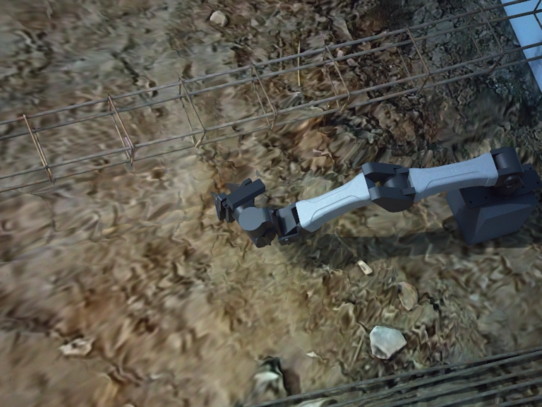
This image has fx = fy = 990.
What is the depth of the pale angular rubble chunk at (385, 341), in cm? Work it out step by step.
Physical span: about 7.9 cm
Edges: (373, 328), (395, 353)
Apparent span = sqrt((395 - 373)^2 + (353 - 328)^2) = 33 px
Depth = focal length * physical span / apparent span = 990 * 7.9 / 33 = 237.0 cm
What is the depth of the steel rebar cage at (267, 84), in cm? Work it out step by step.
Physical span: about 15.3 cm
Edges: (262, 62), (277, 126)
Apparent span = sqrt((277 - 262)^2 + (126 - 62)^2) = 66 px
Depth = focal length * physical span / apparent span = 990 * 15.3 / 66 = 229.5 cm
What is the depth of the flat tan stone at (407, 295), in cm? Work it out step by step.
Physical span: about 6.9 cm
Edges: (402, 282), (412, 308)
Apparent span = sqrt((412 - 402)^2 + (308 - 282)^2) = 28 px
Depth = focal length * physical span / apparent span = 990 * 6.9 / 28 = 244.0 cm
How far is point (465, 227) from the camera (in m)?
2.448
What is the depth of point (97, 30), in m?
2.633
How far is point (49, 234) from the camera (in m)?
2.358
